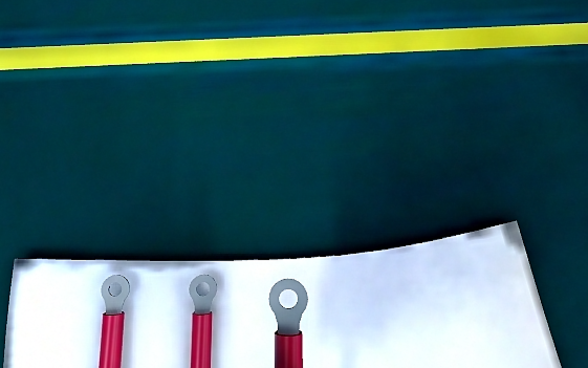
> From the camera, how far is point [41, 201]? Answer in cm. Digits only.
15.5
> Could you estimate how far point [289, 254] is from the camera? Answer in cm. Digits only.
15.6
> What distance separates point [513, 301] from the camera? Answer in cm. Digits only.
15.2
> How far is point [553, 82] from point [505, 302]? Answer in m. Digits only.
0.100
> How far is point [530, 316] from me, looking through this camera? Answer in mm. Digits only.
152
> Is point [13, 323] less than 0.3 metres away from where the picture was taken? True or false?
true
